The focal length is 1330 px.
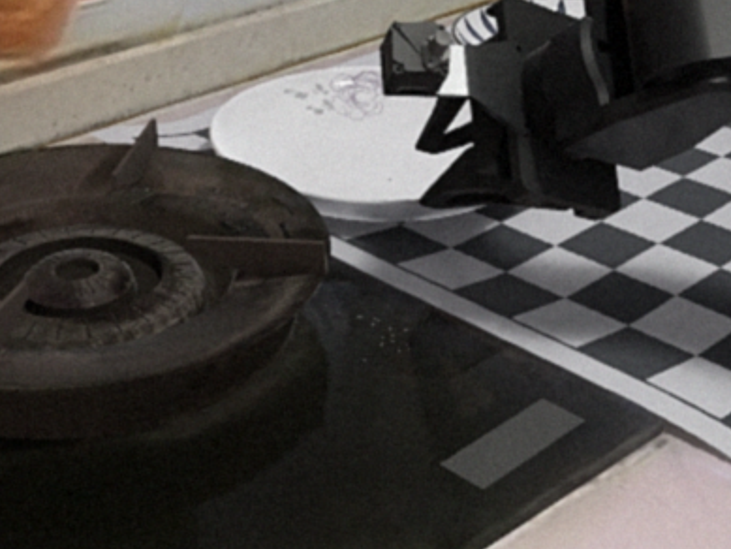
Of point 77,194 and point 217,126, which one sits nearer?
point 77,194

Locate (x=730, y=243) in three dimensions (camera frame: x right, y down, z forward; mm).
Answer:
(207, -18, 775)

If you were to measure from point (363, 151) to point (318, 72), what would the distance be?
3.38 inches

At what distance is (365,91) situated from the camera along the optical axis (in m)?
0.918

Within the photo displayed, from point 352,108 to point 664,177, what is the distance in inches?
8.32

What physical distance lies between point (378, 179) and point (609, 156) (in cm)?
23.3

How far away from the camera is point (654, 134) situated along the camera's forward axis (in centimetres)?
59.3

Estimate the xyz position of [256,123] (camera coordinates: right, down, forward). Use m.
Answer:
(-0.072, -0.100, 0.872)

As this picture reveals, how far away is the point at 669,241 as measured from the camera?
0.775 m

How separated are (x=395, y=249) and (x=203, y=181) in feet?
0.374

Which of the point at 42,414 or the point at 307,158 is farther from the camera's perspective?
the point at 307,158

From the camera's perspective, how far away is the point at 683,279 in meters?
0.736

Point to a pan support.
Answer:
[220,217]

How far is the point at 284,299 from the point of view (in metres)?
0.620

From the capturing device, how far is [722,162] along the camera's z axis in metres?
0.874

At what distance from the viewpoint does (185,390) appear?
0.605 metres

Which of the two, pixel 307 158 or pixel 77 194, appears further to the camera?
pixel 307 158

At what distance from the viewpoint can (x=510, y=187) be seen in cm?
61.6
